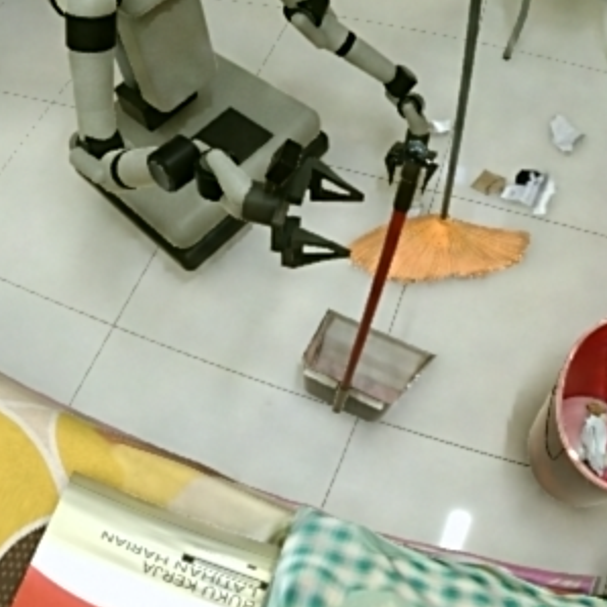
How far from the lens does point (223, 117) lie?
58.01 inches

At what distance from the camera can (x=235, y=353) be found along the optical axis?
1.427 metres

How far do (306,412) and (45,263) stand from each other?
0.771 metres

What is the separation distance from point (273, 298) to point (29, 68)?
1243 mm

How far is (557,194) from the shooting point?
1.551m

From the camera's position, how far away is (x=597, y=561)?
1152 mm

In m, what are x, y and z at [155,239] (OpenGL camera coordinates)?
(-0.338, 0.145, -1.456)

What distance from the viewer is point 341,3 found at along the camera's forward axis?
1.962 meters

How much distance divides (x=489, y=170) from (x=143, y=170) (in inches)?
40.24

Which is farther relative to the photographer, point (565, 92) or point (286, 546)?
point (565, 92)

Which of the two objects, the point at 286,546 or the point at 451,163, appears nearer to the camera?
the point at 286,546

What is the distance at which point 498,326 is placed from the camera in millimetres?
1406

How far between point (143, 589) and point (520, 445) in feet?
2.907

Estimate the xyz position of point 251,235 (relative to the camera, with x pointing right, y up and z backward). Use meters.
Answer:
(-0.126, 0.166, -1.568)

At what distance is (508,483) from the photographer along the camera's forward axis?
4.092 ft

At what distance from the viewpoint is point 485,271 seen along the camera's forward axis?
1461mm

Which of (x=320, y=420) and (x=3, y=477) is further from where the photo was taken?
(x=320, y=420)
